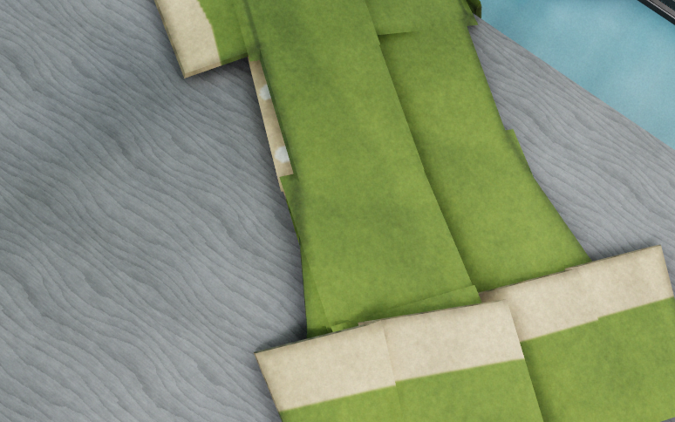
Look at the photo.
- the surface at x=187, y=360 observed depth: 33.5 cm
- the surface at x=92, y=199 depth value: 35.7 cm
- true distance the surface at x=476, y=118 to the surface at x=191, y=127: 15.2 cm
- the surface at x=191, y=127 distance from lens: 38.3 cm
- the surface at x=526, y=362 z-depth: 35.7 cm
